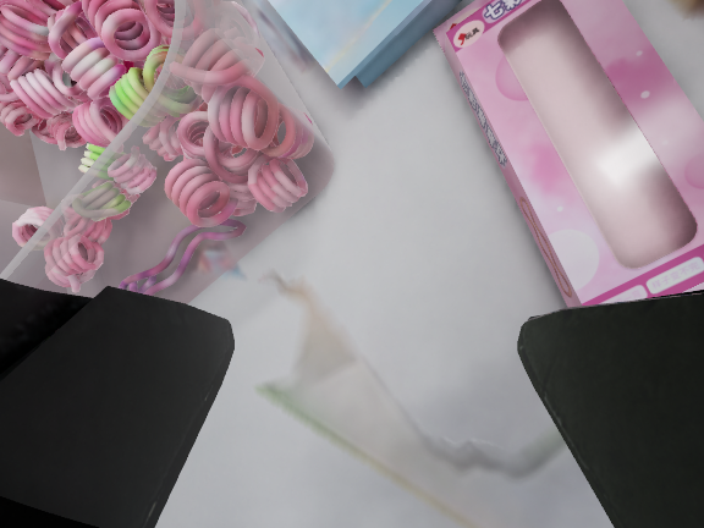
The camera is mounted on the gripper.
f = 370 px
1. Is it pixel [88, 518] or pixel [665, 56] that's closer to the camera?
pixel [88, 518]
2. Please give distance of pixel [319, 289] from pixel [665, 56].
23.7 centimeters
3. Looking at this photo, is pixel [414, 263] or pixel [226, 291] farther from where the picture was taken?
pixel [226, 291]
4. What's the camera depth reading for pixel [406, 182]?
24.5 centimeters
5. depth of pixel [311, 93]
29.2 centimeters
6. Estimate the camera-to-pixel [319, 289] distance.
26.7 centimeters
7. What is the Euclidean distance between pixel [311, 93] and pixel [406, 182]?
11.6 centimeters
